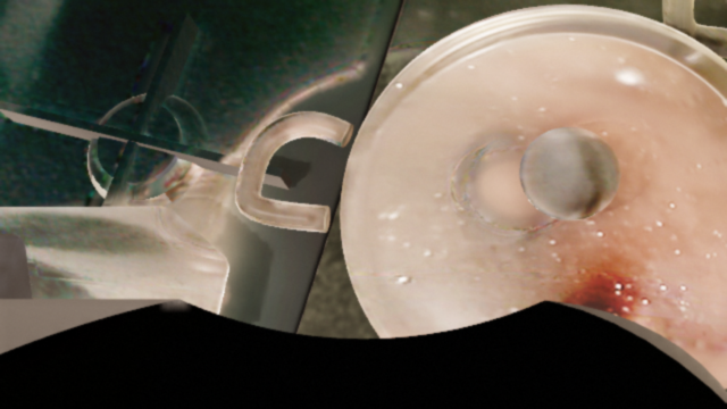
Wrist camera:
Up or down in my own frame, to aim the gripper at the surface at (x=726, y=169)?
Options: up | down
down

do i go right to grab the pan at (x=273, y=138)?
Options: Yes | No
No

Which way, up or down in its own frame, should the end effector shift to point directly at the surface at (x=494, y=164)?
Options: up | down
down

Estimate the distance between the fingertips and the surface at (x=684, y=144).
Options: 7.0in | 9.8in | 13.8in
13.8in

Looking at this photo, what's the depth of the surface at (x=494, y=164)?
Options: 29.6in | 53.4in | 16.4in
16.4in

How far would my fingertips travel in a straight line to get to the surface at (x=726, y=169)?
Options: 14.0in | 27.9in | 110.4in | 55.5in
14.0in

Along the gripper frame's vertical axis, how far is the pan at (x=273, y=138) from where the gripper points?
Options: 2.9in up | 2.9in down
2.9in down

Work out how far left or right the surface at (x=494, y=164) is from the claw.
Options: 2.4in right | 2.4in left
2.4in right

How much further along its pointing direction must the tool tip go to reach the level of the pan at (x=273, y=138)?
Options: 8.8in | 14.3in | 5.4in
14.3in

